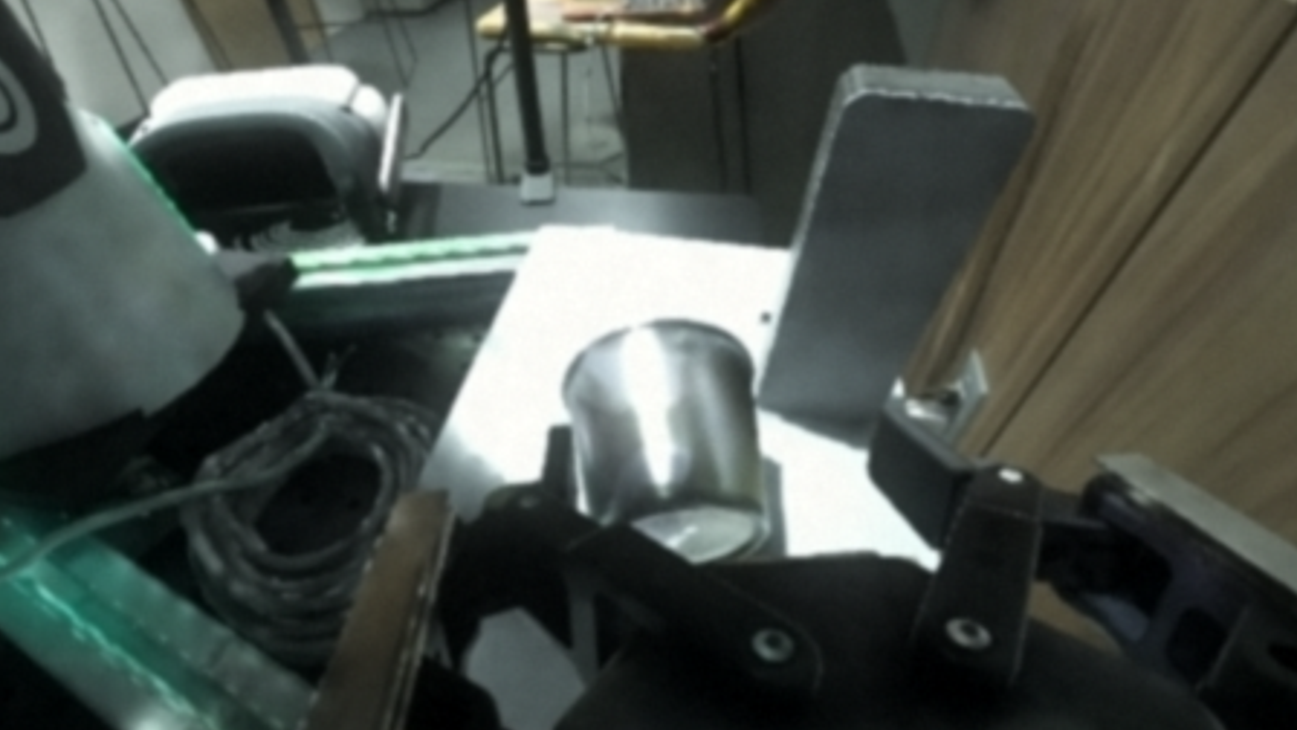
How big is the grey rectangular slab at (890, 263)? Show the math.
Physical span ≈ 12.8 cm
Edges: (846, 422), (945, 73)
Apparent span = √((945 − 846)² + (422 − 73)²) = 363 px
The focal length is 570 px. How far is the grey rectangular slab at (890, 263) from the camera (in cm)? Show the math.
Depth = focal length × physical span ÷ apparent span = 570 × 12.8 ÷ 363 = 20.1 cm
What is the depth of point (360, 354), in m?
0.35
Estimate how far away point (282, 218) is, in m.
0.44
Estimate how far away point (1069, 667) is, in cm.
7.6
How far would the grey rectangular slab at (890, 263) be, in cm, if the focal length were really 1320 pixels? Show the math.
Depth = focal length × physical span ÷ apparent span = 1320 × 12.8 ÷ 363 = 46.5 cm
